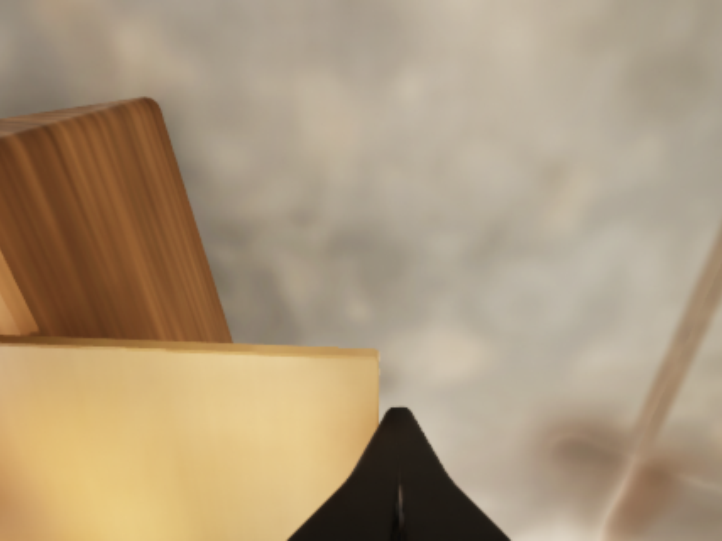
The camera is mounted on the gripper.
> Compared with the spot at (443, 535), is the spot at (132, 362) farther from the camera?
yes
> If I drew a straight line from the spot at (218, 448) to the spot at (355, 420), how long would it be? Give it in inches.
approximately 1.1 inches
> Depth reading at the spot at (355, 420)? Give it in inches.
approximately 3.9 inches
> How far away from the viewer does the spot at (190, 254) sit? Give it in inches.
approximately 6.6 inches
